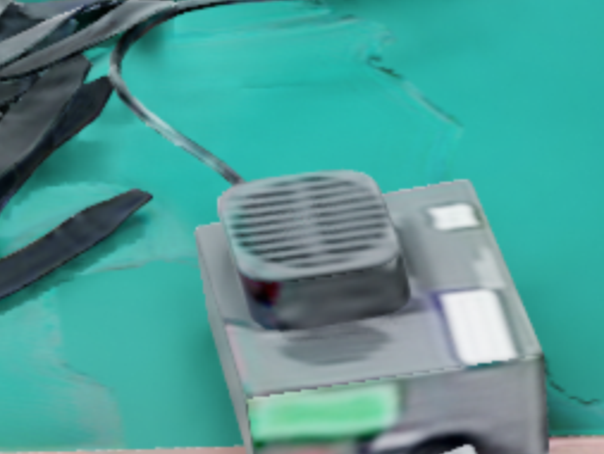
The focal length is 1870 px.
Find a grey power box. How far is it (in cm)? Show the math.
Location: (349, 304)
Endpoints: (224, 376), (532, 325)
Apparent size = √((532 − 224)² + (376 − 325)²) = 312 px
Actual size ≈ 7.2 cm
Distance from the camera = focal length × actual size ÷ apparent size = 1870 × 7.2 ÷ 312 = 43.2 cm
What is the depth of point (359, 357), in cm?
43.1
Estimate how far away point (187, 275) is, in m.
0.518
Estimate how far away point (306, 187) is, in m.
0.469
